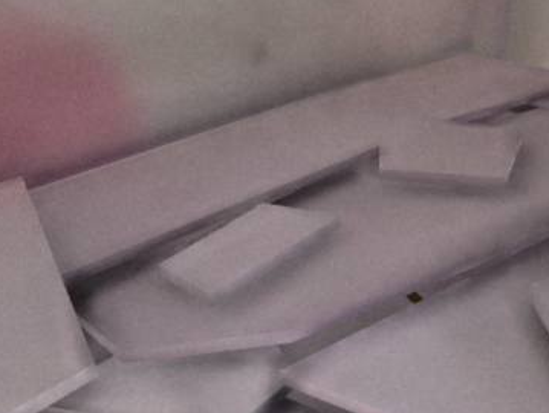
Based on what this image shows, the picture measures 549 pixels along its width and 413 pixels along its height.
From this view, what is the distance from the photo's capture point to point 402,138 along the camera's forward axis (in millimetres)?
155

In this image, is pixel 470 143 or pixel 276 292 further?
pixel 470 143

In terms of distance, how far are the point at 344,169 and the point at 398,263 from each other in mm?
48

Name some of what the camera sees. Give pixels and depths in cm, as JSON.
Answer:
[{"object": "small foam scrap", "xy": [227, 250], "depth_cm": 11.2}]

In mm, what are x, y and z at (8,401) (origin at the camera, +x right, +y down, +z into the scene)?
(-40, 30, 79)

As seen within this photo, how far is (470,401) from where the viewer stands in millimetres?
81

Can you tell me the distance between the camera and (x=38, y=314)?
0.10 metres

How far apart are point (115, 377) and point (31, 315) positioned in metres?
0.02

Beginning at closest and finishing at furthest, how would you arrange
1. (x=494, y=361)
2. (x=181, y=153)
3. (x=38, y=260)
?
(x=494, y=361) → (x=38, y=260) → (x=181, y=153)

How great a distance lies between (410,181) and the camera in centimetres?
13.8

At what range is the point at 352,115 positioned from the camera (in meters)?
0.18

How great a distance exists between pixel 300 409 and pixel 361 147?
8.7 centimetres

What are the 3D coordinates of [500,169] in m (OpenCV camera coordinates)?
(0.060, -0.010, 0.129)

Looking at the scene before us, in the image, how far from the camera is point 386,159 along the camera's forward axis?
0.468 feet

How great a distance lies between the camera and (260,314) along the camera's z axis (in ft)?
0.32

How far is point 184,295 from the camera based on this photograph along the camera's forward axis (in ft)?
0.35

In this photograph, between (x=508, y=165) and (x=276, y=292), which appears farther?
(x=508, y=165)

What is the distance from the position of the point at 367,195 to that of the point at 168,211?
5.3 centimetres
